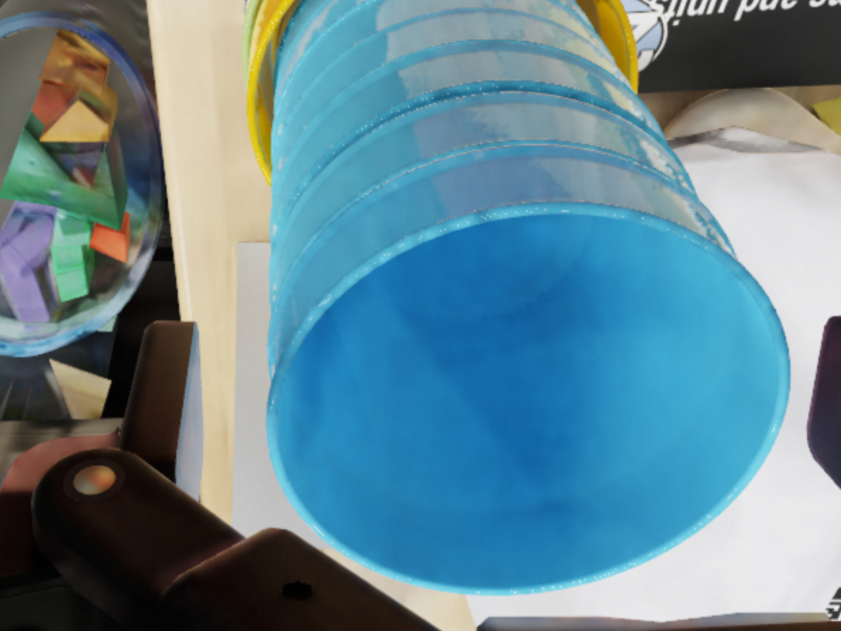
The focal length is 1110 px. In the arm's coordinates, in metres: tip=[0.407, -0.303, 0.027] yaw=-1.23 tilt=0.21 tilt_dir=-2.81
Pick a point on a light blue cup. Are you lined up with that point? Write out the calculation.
Light blue cup: at (569, 356)
Going straight down, the gripper lands at: (414, 63)
Error right in the image ≈ 0.023 m
Error up in the image ≈ -0.030 m
Image right, in the arm's axes = (cos(yaw), sin(yaw)) = (cos(-1.23), sin(-1.23)) = (0.334, -0.942)
Image up, in the arm's axes = (-sin(yaw), cos(yaw)) = (0.942, 0.334)
Move = error right × image right + error up × image up = 0.023 × (0.334, -0.942) + (-0.030) × (0.942, 0.334) = (-0.021, -0.032) m
Target = tip + move = (0.407, -0.303) + (-0.021, -0.032) = (0.386, -0.335) m
Length of the move = √((-0.021)² + (-0.032)²) = 0.038 m
Lined up (within 0.02 m)? 0.038 ≥ 0.02, so no
